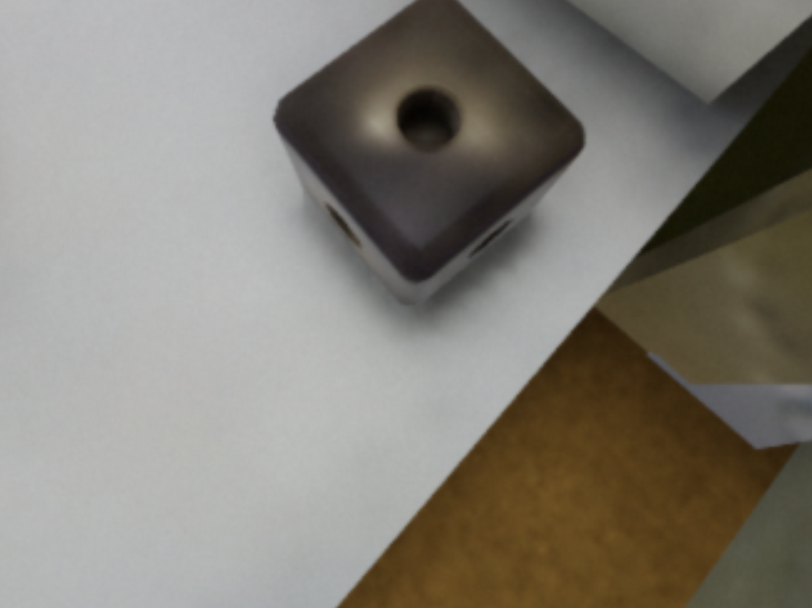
Q: Measure the width of the dark block seen at (x=468, y=150) from the image. I need it in cm. Return JSON.
A: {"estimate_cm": 4.1}
